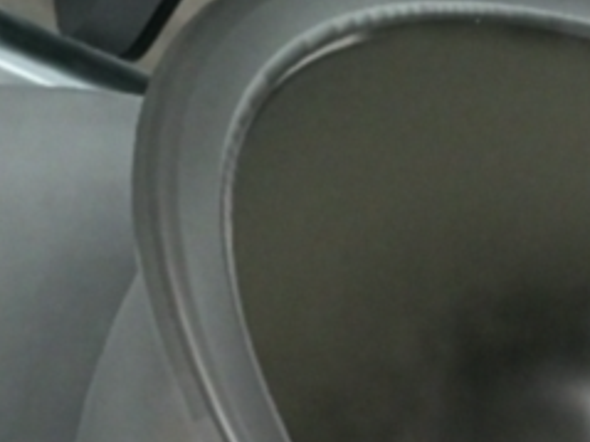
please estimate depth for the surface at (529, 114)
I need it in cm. 30.0cm
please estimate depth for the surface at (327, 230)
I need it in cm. 29.4cm
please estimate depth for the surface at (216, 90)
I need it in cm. 25.1cm
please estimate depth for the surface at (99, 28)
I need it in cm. 31.8cm
